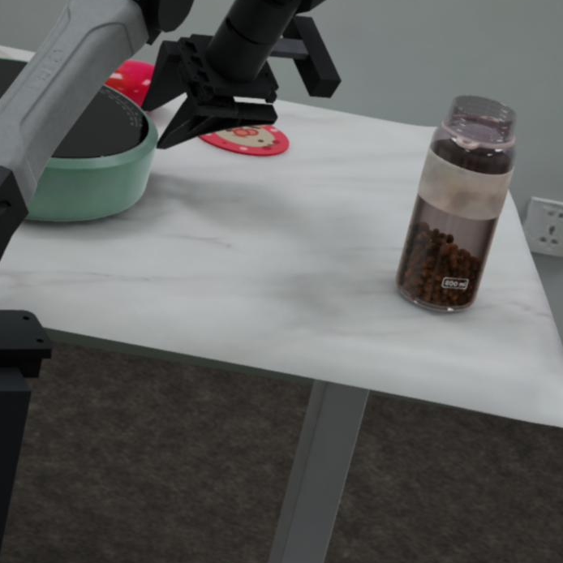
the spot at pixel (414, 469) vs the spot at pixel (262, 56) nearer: The spot at pixel (262, 56).
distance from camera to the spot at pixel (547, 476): 3.51m.
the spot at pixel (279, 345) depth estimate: 2.06m.
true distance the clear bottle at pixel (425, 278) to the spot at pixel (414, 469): 1.30m.
